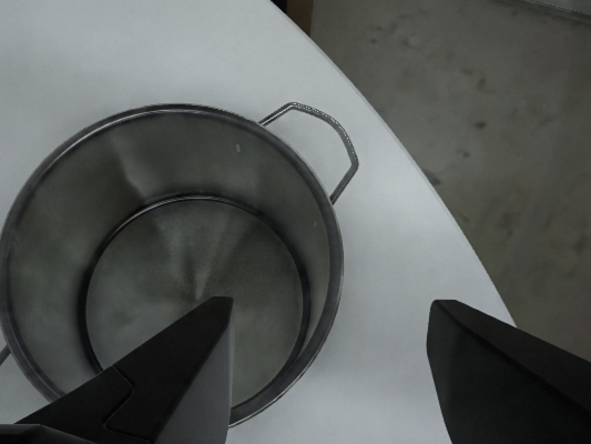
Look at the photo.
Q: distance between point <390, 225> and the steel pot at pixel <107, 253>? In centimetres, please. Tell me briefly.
11 centimetres
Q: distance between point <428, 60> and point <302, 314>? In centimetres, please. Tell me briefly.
101 centimetres
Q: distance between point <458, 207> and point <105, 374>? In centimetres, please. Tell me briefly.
104 centimetres
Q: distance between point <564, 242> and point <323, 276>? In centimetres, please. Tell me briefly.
98 centimetres
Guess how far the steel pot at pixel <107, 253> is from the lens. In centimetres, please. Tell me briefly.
23 centimetres.
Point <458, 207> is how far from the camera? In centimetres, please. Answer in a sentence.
It's 107 centimetres away.
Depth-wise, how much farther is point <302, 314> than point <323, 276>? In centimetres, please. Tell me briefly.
Around 4 centimetres, I think.
